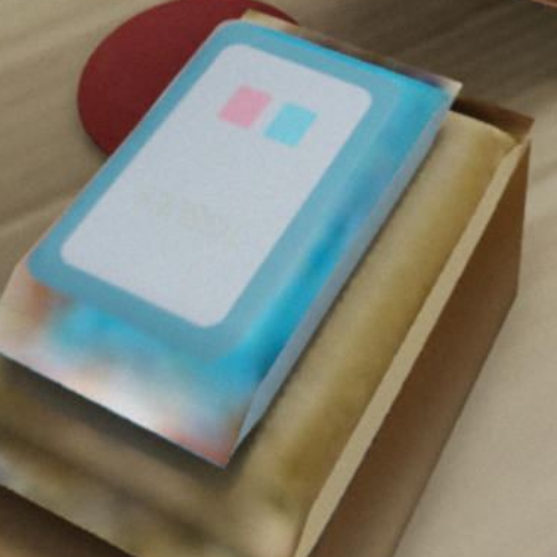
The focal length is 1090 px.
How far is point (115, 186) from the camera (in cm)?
21.3
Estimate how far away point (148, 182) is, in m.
0.213
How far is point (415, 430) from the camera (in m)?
0.272
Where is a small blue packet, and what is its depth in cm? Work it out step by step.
Pixel: (287, 126)
Endpoints: (98, 404), (330, 36)
Size in the image = √((330 - 98)² + (404 - 36)²) = 435 px
Actual size ≈ 9.2 cm
Depth = focal length × actual size / size in the image = 1090 × 9.2 / 435 = 23.1 cm
